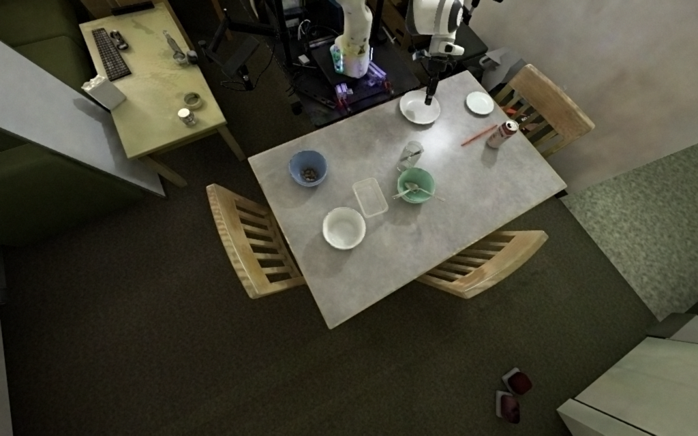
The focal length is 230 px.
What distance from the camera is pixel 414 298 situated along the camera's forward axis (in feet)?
5.130

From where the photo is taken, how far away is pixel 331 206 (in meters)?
0.926

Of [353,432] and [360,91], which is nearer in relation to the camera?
[360,91]

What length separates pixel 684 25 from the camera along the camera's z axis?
41.51 inches

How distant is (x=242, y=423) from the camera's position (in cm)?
129.5

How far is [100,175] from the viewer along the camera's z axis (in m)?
1.243

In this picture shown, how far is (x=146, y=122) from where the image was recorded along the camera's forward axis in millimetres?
1342

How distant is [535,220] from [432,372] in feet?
4.588

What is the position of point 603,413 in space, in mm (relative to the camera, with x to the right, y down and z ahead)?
(1418, 1088, 1270)

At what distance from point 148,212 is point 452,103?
2061 mm

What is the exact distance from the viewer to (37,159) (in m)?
1.021

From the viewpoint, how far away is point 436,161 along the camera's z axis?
102.3 cm

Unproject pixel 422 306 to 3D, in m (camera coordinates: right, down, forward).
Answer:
(0.503, 0.601, 1.553)

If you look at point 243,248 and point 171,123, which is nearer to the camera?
point 243,248

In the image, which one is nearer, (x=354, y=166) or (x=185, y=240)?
(x=354, y=166)

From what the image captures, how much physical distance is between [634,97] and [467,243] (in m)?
1.416

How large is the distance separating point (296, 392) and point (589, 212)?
8.407ft

